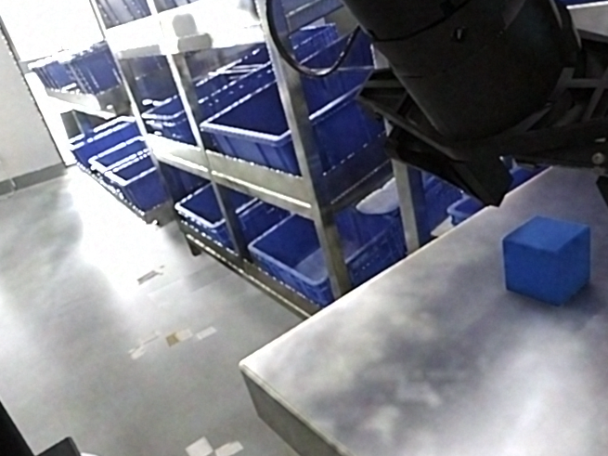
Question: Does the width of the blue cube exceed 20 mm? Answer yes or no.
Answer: yes

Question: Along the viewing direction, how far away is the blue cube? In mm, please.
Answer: 260

